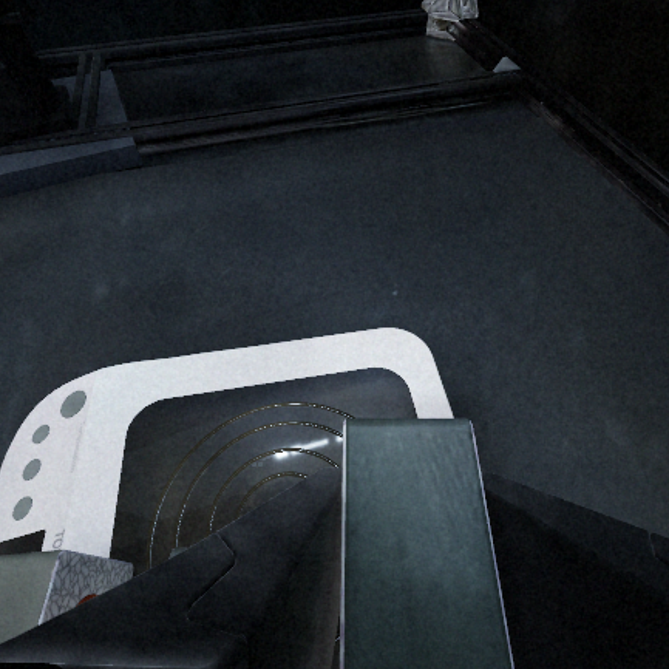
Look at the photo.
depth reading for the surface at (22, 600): 9.7 cm
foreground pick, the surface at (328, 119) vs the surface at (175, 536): The surface at (175, 536)
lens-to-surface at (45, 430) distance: 17.0 cm
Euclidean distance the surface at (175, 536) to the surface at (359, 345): 10.0 cm
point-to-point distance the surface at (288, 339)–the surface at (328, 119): 22.8 cm
